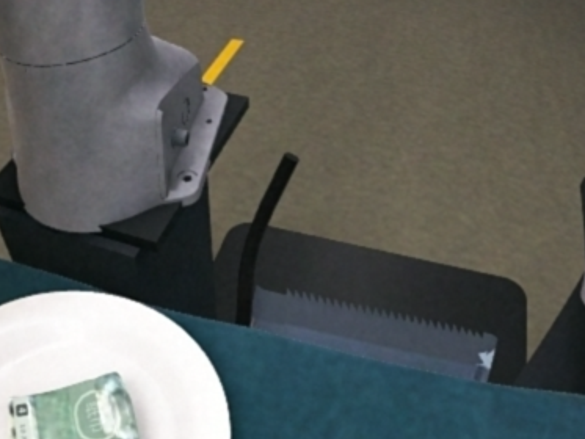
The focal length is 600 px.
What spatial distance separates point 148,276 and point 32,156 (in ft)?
0.44

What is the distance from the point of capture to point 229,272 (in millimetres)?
1147

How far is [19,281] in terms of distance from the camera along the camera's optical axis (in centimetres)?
41.3

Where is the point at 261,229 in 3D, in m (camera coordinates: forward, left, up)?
(0.583, 0.030, -0.010)

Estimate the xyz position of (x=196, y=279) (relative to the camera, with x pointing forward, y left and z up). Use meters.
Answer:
(0.606, 0.097, -0.062)

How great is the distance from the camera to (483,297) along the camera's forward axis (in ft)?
3.72

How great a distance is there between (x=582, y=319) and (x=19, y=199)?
19.06 inches

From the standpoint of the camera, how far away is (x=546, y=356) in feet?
1.79

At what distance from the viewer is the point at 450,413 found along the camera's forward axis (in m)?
0.36

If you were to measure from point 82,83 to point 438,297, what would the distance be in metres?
0.90

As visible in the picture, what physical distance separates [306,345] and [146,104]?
7.93 inches

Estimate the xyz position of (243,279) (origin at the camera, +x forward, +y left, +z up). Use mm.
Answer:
(590, 48, -60)

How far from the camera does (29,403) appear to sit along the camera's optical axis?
31.7 cm

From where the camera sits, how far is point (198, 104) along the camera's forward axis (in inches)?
21.27

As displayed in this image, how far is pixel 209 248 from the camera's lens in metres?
0.62

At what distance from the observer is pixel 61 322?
0.37 meters

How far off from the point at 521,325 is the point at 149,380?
905 millimetres
